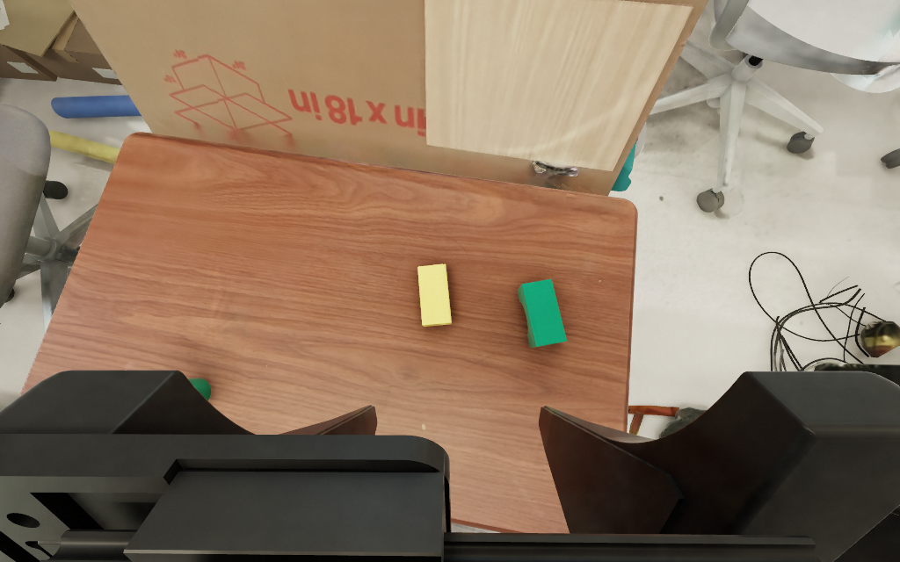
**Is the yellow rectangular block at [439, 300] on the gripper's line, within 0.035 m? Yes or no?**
No.

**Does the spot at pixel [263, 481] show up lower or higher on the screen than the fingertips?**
Lower.

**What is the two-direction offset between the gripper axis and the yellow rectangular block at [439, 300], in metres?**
0.016 m to the left, then 0.061 m down.

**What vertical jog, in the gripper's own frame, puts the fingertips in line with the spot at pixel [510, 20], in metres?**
0.172 m up.

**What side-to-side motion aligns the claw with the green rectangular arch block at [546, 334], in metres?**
0.083 m to the right.

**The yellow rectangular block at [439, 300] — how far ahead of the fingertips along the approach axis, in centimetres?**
18.2 cm.

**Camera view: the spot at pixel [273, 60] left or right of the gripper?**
Left.

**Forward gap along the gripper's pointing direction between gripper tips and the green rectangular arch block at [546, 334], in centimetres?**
14.8 cm.

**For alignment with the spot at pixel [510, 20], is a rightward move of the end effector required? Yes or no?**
Yes.

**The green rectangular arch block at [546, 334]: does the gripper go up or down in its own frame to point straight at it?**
Down.

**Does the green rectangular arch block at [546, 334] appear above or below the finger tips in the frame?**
Above.

